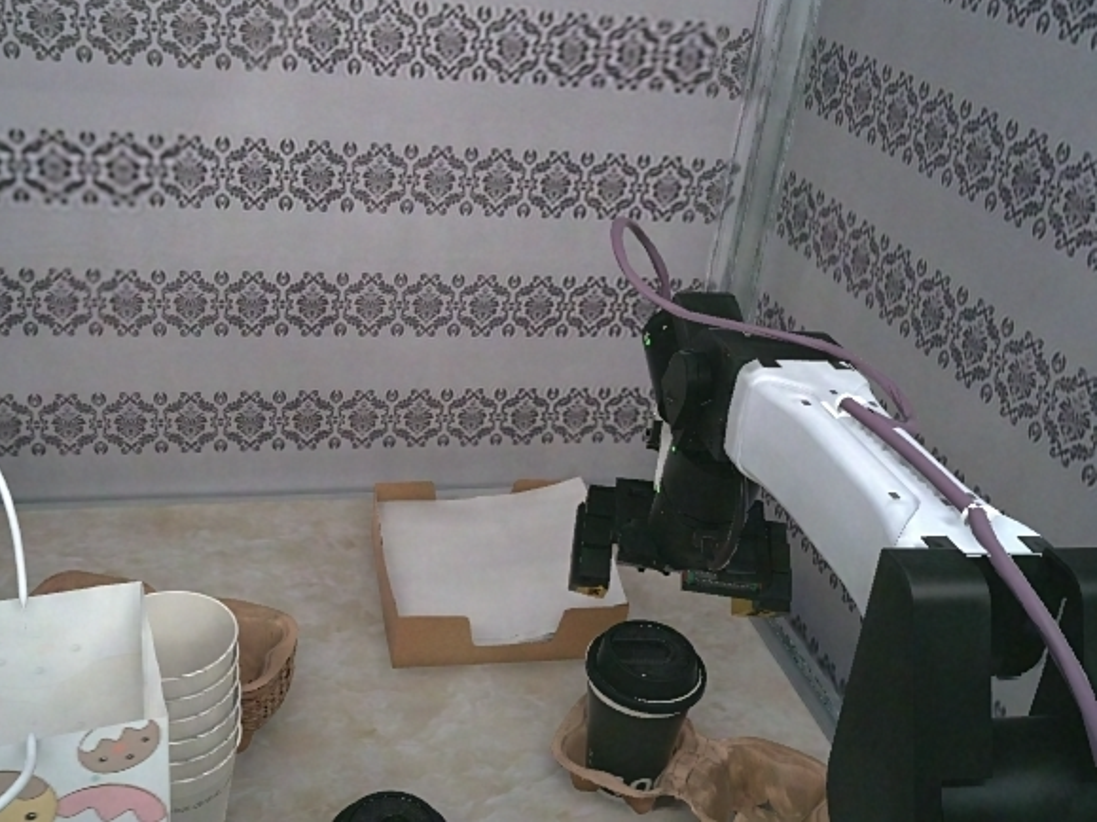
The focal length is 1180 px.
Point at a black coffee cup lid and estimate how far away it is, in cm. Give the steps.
Location: (633, 660)
Opposite edges: (585, 666), (704, 666)
Apparent size = 704 - 585 = 119 px
Real size ≈ 9.2 cm
Distance from the camera = focal length × real size / apparent size = 1180 × 9.2 / 119 = 91.2 cm
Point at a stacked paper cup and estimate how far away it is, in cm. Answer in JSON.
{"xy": [211, 762], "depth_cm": 74.9}
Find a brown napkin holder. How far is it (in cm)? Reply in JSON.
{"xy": [436, 646], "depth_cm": 101.0}
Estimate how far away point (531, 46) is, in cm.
112.0
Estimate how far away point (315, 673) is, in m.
1.00
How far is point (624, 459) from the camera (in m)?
1.36
